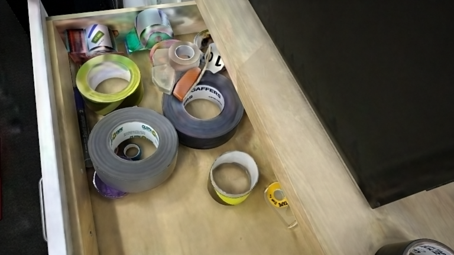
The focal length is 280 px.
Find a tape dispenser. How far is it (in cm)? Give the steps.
Location: (171, 74)
Edges: (170, 47), (199, 81)
Span in the image = sqrt((199 - 170)^2 + (81 - 47)^2) = 45 px
Real span ≈ 9.0 cm
Distance from the camera = focal length * real span / span in the image = 280 * 9.0 / 45 = 56.0 cm
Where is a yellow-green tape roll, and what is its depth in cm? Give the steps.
Location: (127, 66)
Edges: (80, 92), (140, 73)
Span in the image = sqrt((140 - 80)^2 + (92 - 73)^2) = 63 px
Real span ≈ 11.1 cm
Distance from the camera = focal length * real span / span in the image = 280 * 11.1 / 63 = 49.3 cm
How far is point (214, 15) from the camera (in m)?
0.493
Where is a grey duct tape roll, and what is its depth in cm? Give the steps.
Location: (139, 173)
Edges: (88, 149), (177, 149)
Span in the image = 177 - 88 = 89 px
Real span ≈ 13.7 cm
Distance from the camera = focal length * real span / span in the image = 280 * 13.7 / 89 = 43.1 cm
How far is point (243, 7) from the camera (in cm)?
51.6
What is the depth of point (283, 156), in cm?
37.7
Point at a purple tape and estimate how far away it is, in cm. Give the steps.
Location: (116, 193)
Edges: (92, 179), (121, 197)
Span in the image = sqrt((121 - 92)^2 + (197 - 179)^2) = 34 px
Real span ≈ 5.6 cm
Distance from the camera = focal length * real span / span in the image = 280 * 5.6 / 34 = 46.1 cm
